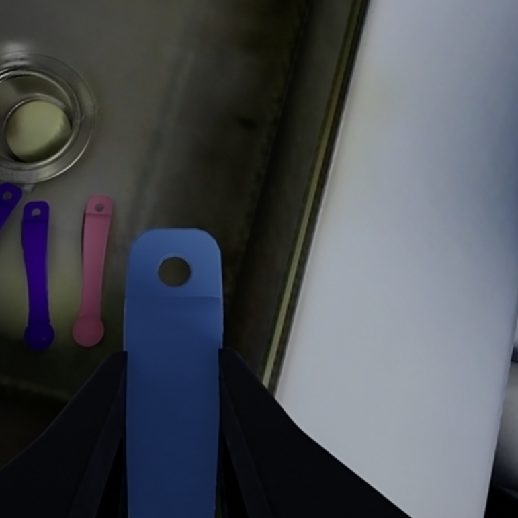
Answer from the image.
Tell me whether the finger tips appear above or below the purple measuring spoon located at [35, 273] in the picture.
Below.

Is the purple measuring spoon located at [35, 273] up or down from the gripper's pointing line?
Down.

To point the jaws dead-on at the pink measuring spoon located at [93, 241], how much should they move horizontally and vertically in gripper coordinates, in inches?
Left: 2.4 inches, down: 5.2 inches.

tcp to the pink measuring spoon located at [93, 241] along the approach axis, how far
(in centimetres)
Roughly 29.0 centimetres.

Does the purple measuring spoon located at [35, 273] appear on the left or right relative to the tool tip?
Left.

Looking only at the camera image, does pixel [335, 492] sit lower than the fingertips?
Yes.

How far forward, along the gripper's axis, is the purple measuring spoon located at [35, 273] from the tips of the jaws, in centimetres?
Roughly 28.0 centimetres.

